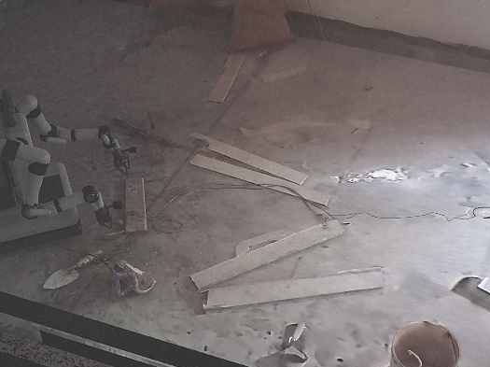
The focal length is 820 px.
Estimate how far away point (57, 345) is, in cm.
369.6
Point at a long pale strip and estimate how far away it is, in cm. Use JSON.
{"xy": [306, 291], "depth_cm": 396.9}
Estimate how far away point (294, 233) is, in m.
4.278
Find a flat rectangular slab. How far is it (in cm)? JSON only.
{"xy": [134, 213], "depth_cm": 437.3}
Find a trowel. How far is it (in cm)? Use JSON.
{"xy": [59, 281], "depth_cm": 402.1}
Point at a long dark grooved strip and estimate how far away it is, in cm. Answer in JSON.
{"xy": [151, 135], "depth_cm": 489.5}
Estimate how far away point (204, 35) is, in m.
5.668
